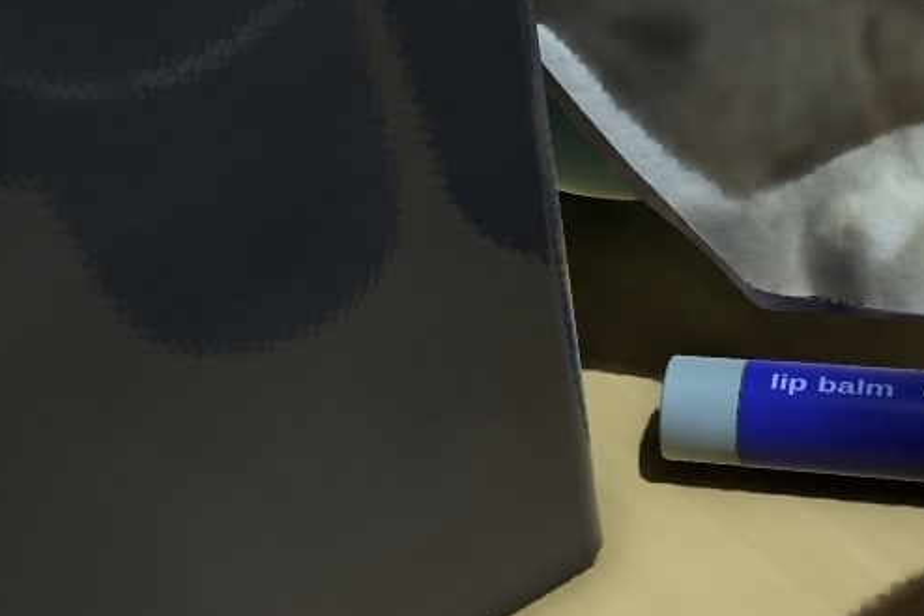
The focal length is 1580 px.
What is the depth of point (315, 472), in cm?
24.0
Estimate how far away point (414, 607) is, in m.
0.280
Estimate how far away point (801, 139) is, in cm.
28.4
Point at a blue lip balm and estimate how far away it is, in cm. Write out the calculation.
Pixel: (859, 424)
Edge pixels: (817, 471), (826, 364)
Span in pixels = sqrt((826 - 817)^2 + (471 - 364)^2) = 107 px
Actual span ≈ 2.0 cm
Distance from the camera = focal length * actual span / span in pixels = 1580 * 2.0 / 107 = 29.5 cm
